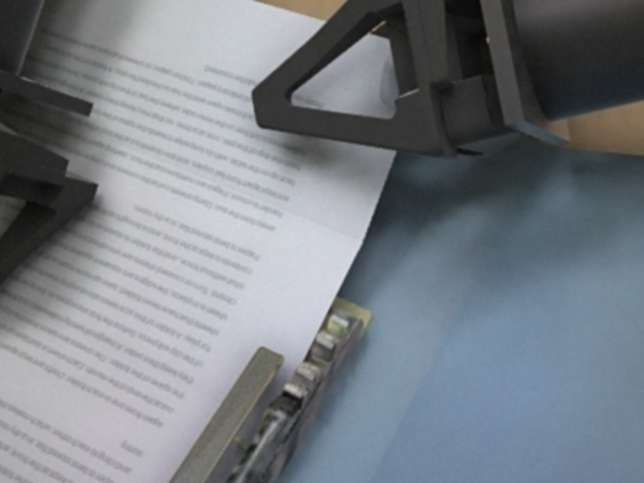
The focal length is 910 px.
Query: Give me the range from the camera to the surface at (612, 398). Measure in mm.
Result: 296mm.
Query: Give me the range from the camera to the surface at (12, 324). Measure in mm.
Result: 352mm.
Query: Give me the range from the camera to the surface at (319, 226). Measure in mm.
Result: 343mm.
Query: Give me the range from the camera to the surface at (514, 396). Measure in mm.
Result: 309mm.
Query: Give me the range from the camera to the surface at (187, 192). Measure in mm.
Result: 362mm.
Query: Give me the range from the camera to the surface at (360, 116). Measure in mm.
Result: 306mm.
